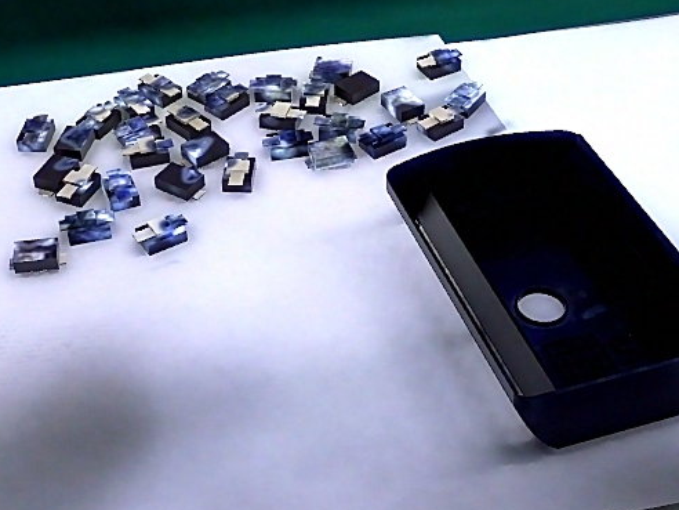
1. Say which is nearer to the lens: the spot at pixel (24,4) or the black housing seen at (556,195).
(A) the spot at pixel (24,4) (B) the black housing seen at (556,195)
B
2. Is the spot at pixel (399,503) in excess of 0.2m from the lens?
(A) No (B) Yes
B
3. please estimate depth for the spot at pixel (563,89)
(A) 0.845m (B) 0.193m (C) 0.315m (D) 0.516m
A
4. what depth is the small electronic component seen at (155,235) at
(A) 1.326m (B) 2.462m (C) 4.570m (D) 0.715m
D
5. When you look at this photo, can you tell me which of the two, the spot at pixel (69,454) or the spot at pixel (174,237), is positioned farther away from the camera that took it?
(A) the spot at pixel (174,237) (B) the spot at pixel (69,454)
A
6. Camera distance of the spot at pixel (340,335)?
(A) 0.945m (B) 0.665m
B
